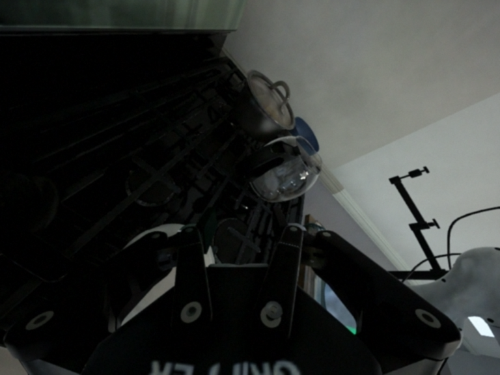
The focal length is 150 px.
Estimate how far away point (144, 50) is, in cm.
30.8
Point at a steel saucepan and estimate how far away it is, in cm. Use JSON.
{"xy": [242, 110], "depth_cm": 42.0}
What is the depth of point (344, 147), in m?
0.745
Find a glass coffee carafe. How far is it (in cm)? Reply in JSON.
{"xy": [272, 165], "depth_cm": 32.0}
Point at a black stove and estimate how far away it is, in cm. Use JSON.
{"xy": [73, 105], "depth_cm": 21.8}
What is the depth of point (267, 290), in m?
0.055
